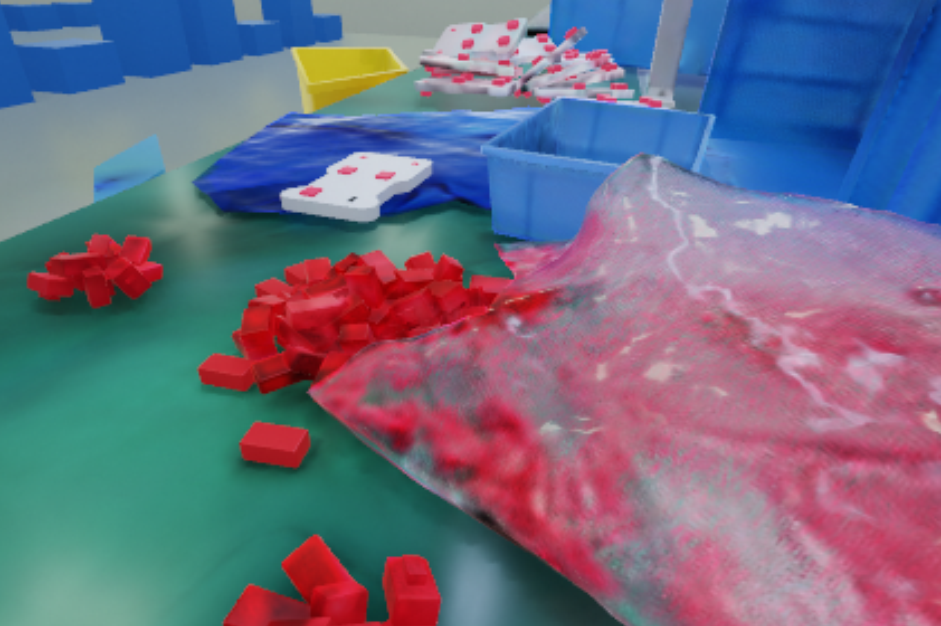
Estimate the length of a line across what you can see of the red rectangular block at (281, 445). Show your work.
Real span ≈ 2.3 cm
Endpoints: (241, 439), (308, 449)
Span in pixels = √((308 − 241)² + (449 − 439)²) = 68 px
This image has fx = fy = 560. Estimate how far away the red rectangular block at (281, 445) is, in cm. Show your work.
Distance = focal length × real span ÷ span in pixels = 560 × 2.3 ÷ 68 = 18.9 cm
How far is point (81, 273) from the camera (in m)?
0.275
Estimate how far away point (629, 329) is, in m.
0.181
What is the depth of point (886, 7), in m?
0.524
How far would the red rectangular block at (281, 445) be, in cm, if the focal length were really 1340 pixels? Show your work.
Distance = focal length × real span ÷ span in pixels = 1340 × 2.3 ÷ 68 = 45.3 cm
